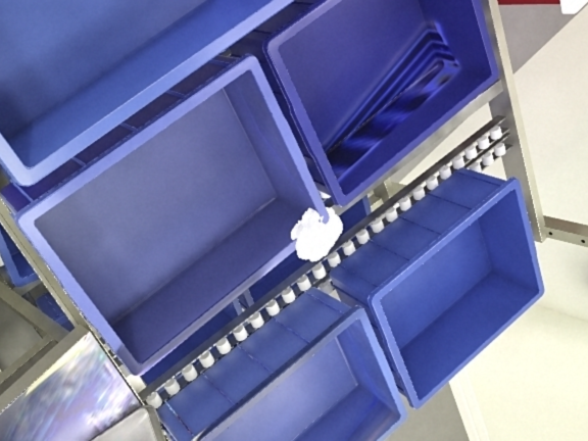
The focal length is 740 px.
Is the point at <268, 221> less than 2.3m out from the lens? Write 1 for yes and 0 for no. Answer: 1
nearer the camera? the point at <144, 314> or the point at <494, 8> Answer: the point at <144, 314>
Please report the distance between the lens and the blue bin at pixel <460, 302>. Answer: 1.96m
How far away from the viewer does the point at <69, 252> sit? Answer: 1.32m
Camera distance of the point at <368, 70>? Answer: 1.58m
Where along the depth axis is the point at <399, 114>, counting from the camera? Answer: 1.59m
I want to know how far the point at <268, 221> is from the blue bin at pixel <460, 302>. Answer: 0.71m
